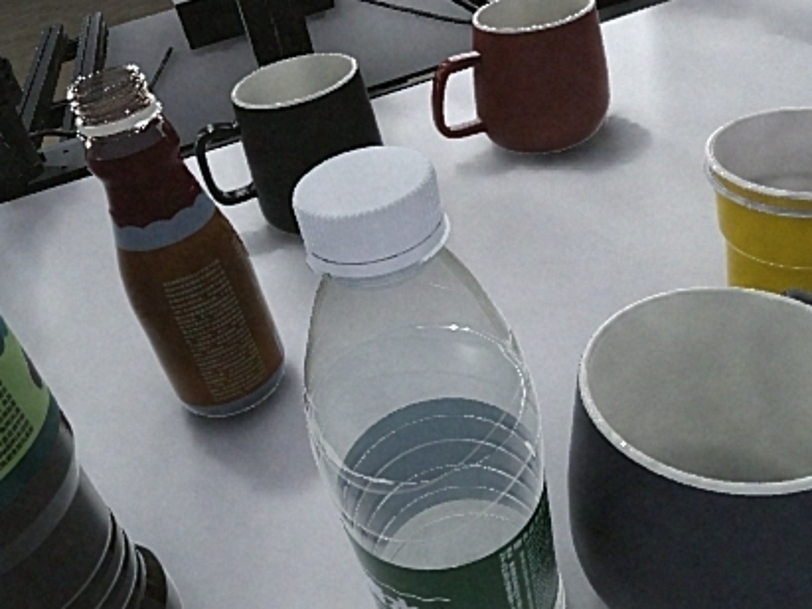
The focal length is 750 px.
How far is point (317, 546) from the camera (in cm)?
29.5
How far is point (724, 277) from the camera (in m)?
0.374
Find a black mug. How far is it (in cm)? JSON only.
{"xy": [324, 119], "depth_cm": 44.7}
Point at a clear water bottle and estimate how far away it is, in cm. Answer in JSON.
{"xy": [459, 505], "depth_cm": 17.4}
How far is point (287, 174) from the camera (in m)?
0.463
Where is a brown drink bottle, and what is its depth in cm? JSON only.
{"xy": [216, 289], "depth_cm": 32.9}
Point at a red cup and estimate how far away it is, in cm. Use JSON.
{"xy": [532, 86], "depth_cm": 47.8}
